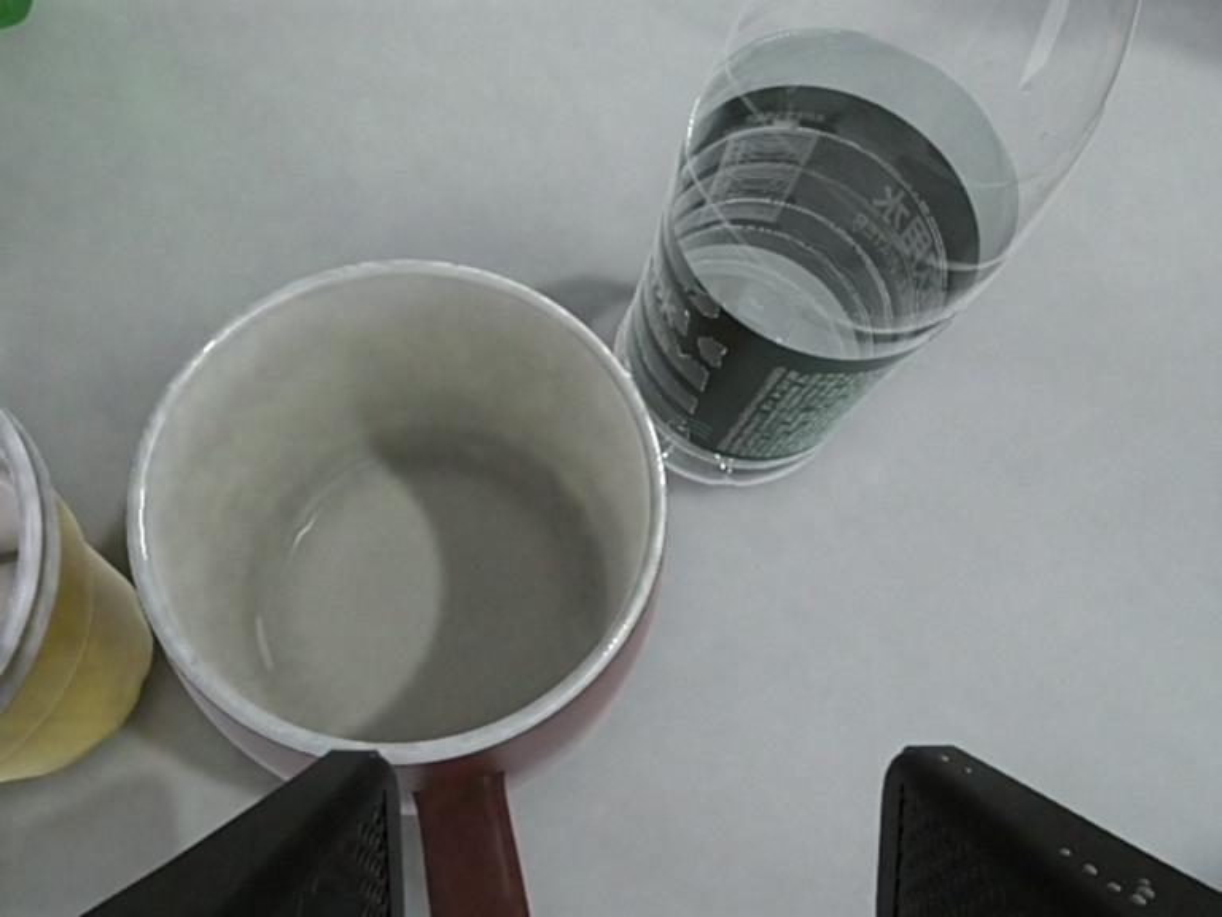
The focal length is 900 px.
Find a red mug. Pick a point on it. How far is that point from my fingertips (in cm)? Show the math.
Where the fingertips would meet: at (641, 837), depth: about 8.0 cm
Red mug: at (331, 527), depth: about 21.3 cm
Forward = object depth - fingertip depth = 21.3 - 8.0 = 13.3 cm
Right of the fingertips: about -6.9 cm
Down from the fingertips: about -1.7 cm
Total distance = sqrt(forward^2 + right^2 + down^2) = sqrt(13.3^2 + (-6.9)^2 + (-1.7)^2) = 15.1 cm
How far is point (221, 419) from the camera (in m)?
0.16
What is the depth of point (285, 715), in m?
0.19
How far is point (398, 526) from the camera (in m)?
0.21
